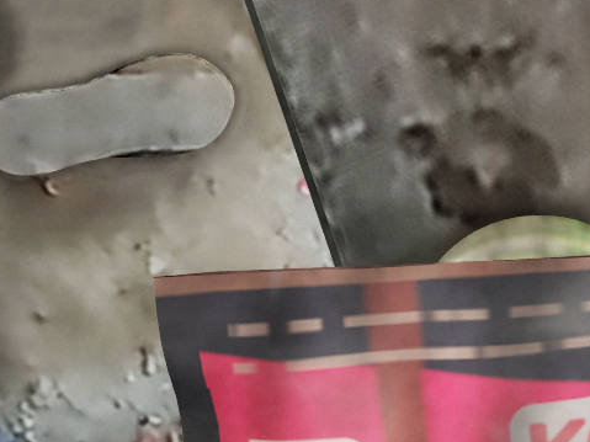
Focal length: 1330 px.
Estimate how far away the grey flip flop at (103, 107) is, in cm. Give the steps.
Physical size ≈ 8.5 cm
Endpoints: (98, 76), (112, 157)
Apparent size = sqrt((112 - 98)^2 + (157 - 76)^2) = 82 px
Depth = focal length * physical size / apparent size = 1330 * 8.5 / 82 = 137.9 cm
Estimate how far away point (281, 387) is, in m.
0.161
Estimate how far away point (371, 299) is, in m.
0.159
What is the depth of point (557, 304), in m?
0.157
